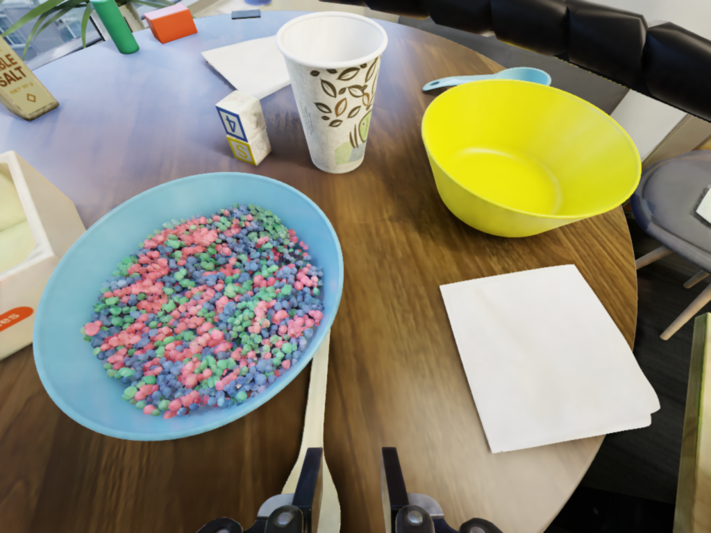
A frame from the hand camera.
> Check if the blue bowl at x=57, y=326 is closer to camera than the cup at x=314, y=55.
Yes
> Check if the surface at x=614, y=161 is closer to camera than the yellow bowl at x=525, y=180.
Yes
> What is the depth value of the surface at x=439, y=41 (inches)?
18.7 in
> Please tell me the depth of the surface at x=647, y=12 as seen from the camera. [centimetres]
110.7 cm
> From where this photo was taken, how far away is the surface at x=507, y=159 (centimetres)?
32.9 cm
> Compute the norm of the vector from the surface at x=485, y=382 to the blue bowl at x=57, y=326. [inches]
10.6 in
